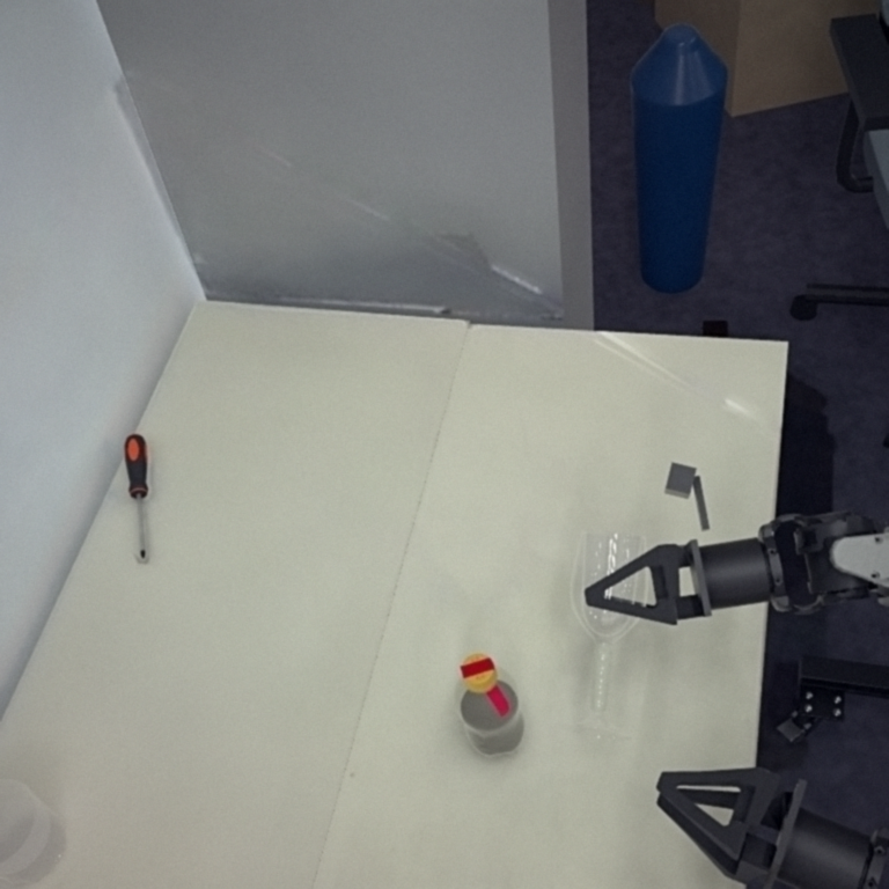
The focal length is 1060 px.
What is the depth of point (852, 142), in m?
1.801
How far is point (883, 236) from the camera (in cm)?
238.3
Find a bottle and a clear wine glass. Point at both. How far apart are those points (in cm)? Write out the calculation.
Bottle: pixel (500, 703), depth ~ 96.4 cm
Clear wine glass: pixel (594, 560), depth ~ 93.3 cm
Gap across the image ~ 15.5 cm
Depth gap = 96.4 - 93.3 = 3.1 cm
Total distance = sqrt(gap across the image**2 + depth gap**2) = sqrt(15.5**2 + 3.1**2) = 15.8 cm
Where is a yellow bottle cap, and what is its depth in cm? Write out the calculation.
Pixel: (474, 676)
Opposite edges: (473, 655), (484, 688)
Apparent span = sqrt((484 - 473)**2 + (688 - 655)**2) = 35 px
True span ~ 3.1 cm
Distance from the camera = focal length * true span / apparent span = 1060 * 3.1 / 35 = 93.9 cm
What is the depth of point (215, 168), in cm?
138.9
